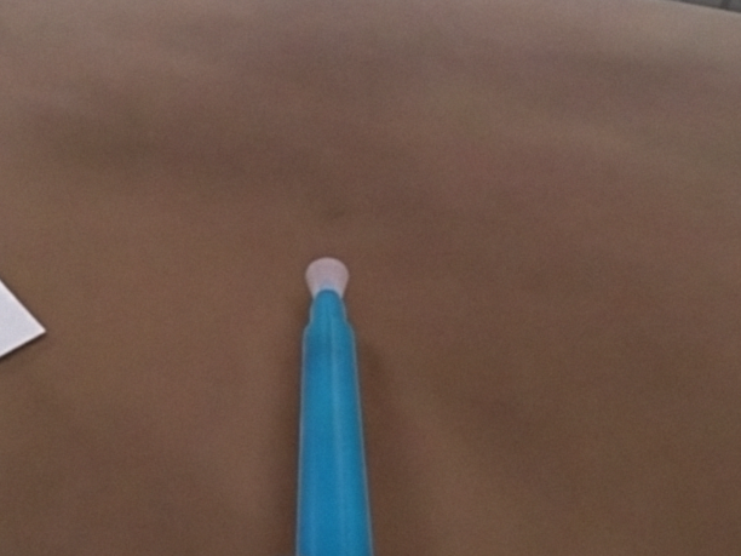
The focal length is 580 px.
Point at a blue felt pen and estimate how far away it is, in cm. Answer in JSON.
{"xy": [327, 544], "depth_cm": 10.9}
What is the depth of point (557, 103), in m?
0.382
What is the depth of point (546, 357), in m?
0.207
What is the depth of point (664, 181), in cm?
30.4
